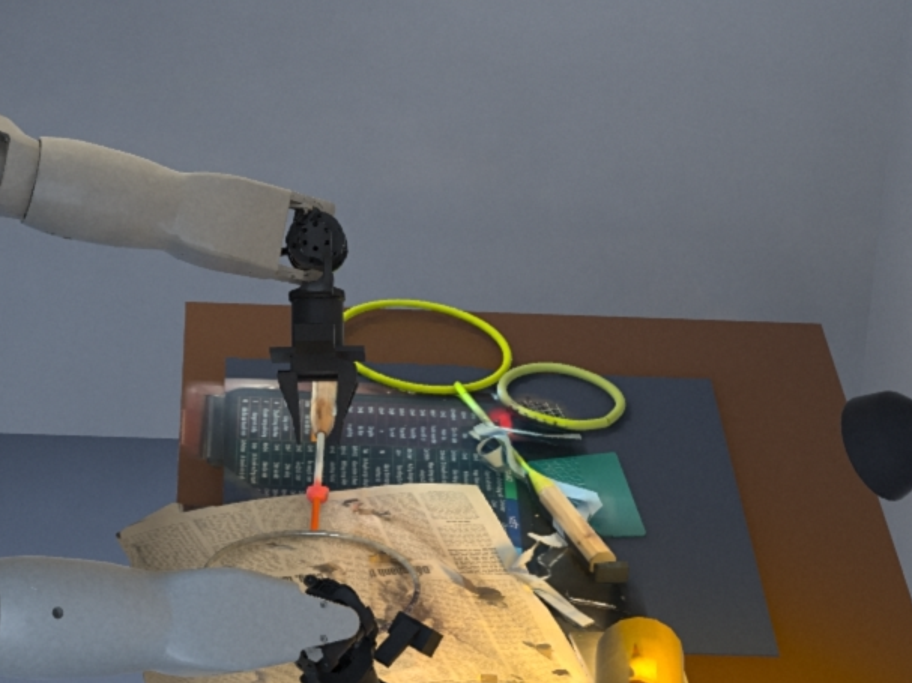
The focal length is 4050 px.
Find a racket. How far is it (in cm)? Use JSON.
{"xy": [504, 385], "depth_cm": 459.5}
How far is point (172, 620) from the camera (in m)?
3.483
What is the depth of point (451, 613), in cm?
407.5
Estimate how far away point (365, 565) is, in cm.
414.8
